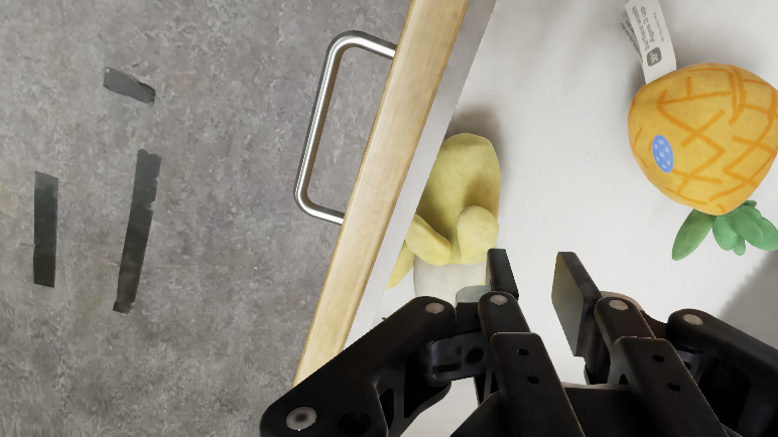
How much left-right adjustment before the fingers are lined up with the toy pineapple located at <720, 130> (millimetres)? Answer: right: 106 millimetres
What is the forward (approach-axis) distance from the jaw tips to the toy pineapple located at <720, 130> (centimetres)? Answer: 7.5 centimetres
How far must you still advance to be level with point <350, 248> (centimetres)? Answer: 2.2 centimetres
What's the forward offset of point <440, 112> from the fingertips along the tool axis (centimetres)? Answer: 4.6 centimetres
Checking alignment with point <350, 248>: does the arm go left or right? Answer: left
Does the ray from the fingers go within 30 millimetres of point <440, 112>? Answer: no
